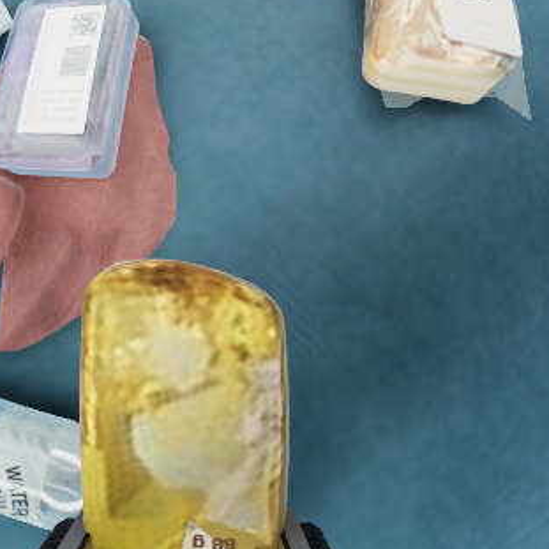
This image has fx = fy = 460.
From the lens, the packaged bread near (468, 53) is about 19.0 centimeters away.
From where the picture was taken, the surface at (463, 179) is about 24.2 centimeters away.
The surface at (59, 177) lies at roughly 20.0 centimeters from the camera.
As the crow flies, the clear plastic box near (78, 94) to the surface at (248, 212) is 9.8 centimeters.
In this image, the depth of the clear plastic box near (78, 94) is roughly 16.9 centimeters.
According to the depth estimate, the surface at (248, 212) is 22.5 centimeters from the camera.
